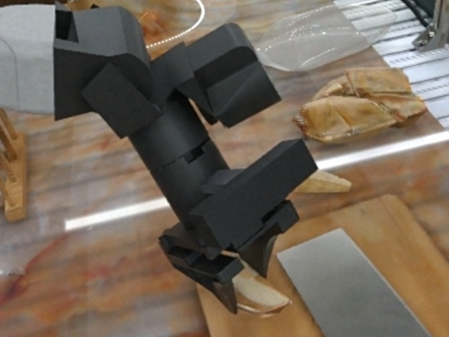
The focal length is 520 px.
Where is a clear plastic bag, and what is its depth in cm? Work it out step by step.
Location: (283, 51)
Edge pixels: (319, 8), (334, 60)
Apparent span = sqrt((334 - 319)^2 + (60 - 8)^2) = 54 px
Physical span: about 8.5 cm
Distance = focal length * physical span / apparent span = 520 * 8.5 / 54 = 81.9 cm
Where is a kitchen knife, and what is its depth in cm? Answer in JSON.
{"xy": [343, 307], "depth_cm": 48.3}
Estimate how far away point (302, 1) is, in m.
0.967
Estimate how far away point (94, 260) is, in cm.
58.5
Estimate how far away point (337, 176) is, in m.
0.616
